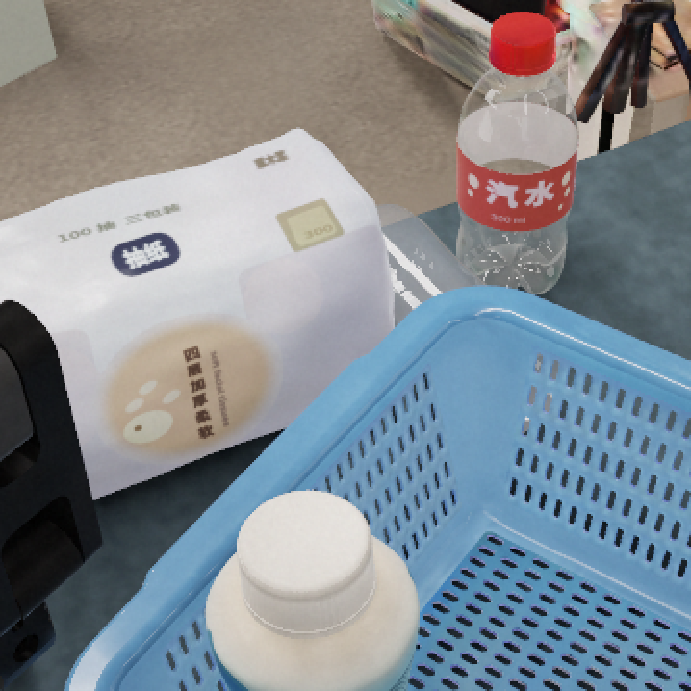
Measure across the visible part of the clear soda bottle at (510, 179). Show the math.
Real size ≈ 5.8 cm
Endpoints: (456, 179), (575, 179)
Apparent size = 575 − 456 = 119 px
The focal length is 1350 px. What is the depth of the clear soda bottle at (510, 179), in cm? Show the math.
Distance = focal length × real size / apparent size = 1350 × 5.8 / 119 = 65.8 cm
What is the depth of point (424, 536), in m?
0.583
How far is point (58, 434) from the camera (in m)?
0.213
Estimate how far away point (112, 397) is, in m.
0.574
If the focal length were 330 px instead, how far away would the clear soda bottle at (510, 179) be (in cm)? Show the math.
Distance = focal length × real size / apparent size = 330 × 5.8 / 119 = 16.1 cm
